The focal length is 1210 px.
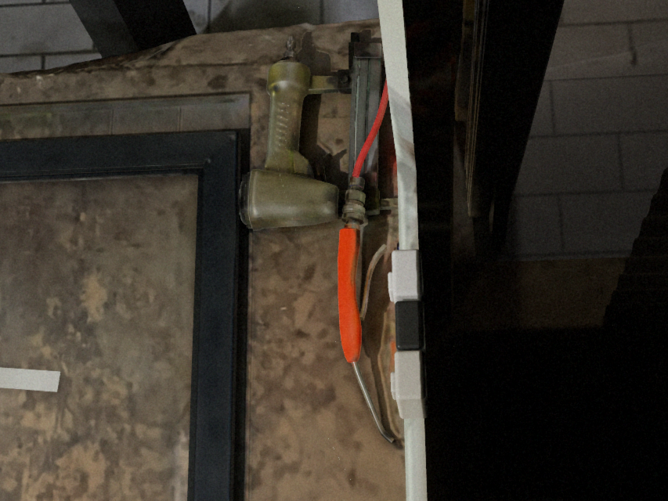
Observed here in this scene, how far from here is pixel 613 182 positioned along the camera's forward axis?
2.13 metres

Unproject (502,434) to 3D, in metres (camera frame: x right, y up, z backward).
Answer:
(0.271, -0.297, -1.952)

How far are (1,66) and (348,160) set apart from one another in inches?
50.88

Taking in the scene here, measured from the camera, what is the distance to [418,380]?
0.84 metres

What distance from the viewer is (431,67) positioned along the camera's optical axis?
3.757ft

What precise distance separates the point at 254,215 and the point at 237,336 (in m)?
0.12

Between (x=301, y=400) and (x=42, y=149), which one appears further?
(x=42, y=149)

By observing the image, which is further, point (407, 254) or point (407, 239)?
point (407, 239)

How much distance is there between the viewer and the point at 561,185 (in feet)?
7.00

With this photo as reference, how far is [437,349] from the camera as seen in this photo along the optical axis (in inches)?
79.03

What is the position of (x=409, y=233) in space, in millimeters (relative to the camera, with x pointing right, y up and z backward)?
(62, 14, -985)

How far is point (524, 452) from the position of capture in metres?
1.94

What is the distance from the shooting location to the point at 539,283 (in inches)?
79.82

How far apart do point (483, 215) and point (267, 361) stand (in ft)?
3.24

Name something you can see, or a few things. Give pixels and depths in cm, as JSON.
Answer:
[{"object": "orange air hose attachment", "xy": [346, 309], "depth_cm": 117.0}]

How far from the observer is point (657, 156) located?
213.6cm

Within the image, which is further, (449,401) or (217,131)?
(449,401)

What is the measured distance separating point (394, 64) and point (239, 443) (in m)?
0.48
